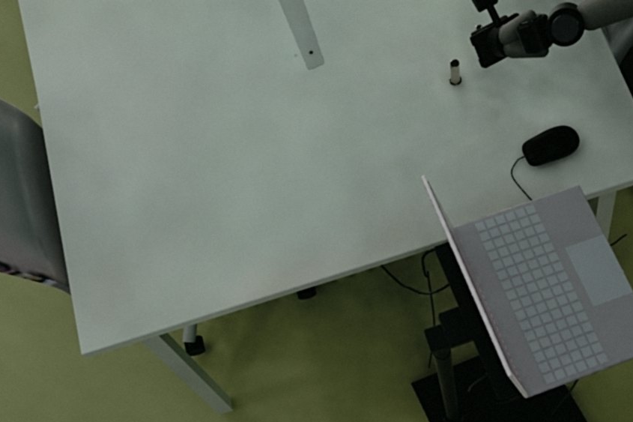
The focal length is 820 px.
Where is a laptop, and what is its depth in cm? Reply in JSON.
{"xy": [532, 260], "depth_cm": 135.9}
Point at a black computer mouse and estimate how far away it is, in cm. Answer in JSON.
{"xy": [544, 145], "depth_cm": 158.6}
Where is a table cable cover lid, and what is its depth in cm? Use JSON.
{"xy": [302, 18], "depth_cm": 177.5}
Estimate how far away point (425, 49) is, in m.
1.718
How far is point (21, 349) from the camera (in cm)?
241.5
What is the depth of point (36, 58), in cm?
182.4
